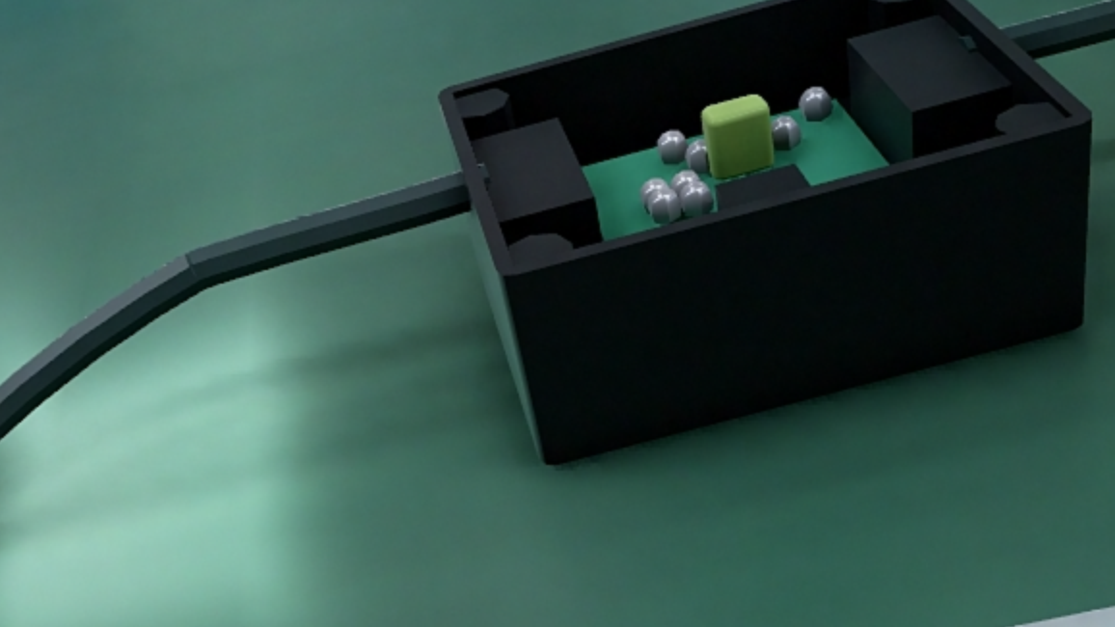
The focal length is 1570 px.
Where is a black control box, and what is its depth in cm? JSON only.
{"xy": [625, 178], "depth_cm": 20.5}
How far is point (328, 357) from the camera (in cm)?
21.6
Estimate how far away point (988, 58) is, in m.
0.187
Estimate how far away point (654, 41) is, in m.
0.207
